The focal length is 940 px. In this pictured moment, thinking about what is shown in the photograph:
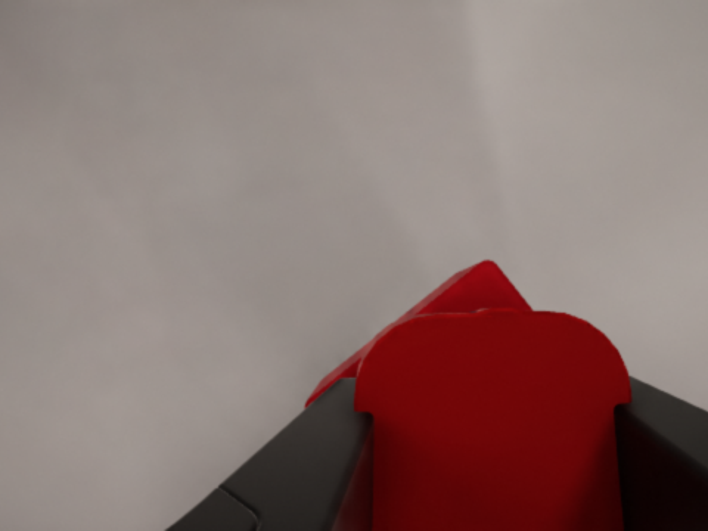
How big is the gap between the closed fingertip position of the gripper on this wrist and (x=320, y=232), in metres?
0.087

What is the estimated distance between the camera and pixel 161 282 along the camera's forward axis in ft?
0.633

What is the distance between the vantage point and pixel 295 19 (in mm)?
195

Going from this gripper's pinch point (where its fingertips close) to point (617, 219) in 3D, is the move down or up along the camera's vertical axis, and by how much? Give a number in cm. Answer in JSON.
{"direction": "up", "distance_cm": 2.8}

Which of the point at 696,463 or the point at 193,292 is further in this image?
the point at 193,292

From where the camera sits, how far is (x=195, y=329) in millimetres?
192

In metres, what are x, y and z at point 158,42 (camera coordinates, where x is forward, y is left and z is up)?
(0.196, 0.040, 0.046)

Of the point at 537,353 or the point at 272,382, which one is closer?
the point at 537,353

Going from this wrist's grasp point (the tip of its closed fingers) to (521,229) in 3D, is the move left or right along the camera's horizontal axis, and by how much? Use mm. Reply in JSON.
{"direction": "right", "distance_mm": 22}

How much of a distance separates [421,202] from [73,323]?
75 millimetres

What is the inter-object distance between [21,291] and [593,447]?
135mm

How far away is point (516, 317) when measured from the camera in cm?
9.6

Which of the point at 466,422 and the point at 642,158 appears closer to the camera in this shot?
the point at 466,422

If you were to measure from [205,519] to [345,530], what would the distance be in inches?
0.48

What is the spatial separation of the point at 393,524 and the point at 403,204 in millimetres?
106

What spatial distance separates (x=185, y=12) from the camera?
0.196 meters

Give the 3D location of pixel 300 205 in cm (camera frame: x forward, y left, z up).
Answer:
(19.3, 1.1, 1.2)

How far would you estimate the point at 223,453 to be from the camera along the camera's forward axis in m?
0.191

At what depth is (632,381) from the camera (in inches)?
4.04

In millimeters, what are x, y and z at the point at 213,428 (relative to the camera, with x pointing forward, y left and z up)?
(191, 29, -33)

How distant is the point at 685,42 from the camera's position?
19.4 centimetres

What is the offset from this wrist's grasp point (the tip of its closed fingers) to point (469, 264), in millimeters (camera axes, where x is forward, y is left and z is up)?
(80, -11, 18)

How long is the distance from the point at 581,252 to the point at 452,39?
52 millimetres

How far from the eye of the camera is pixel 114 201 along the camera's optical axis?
0.636ft

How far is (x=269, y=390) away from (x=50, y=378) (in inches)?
1.74
